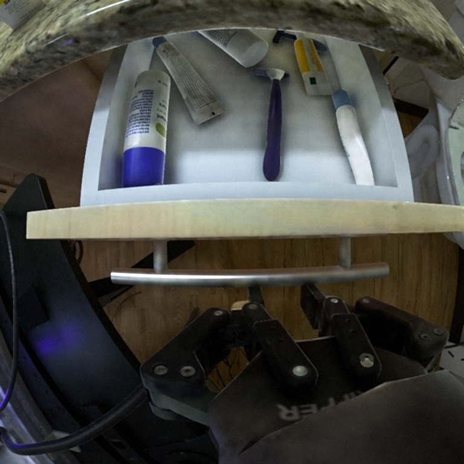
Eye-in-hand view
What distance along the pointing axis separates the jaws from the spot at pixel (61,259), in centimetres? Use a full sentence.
The forward distance from the fingertips along the approach axis to the spot at pixel (61,259) is 1.9cm.
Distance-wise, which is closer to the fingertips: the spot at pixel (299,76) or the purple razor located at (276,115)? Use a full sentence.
Comparing distances from the fingertips to the spot at pixel (299,76) and to the purple razor located at (276,115), the shorter one belongs to the purple razor located at (276,115).
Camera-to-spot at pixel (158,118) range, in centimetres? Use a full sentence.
In camera coordinates, the spot at pixel (158,118) has a depth of 16.5cm.
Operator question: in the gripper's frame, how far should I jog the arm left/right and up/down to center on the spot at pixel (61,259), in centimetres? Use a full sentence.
It's 20.6cm to the left and 1.4cm up in the gripper's frame.
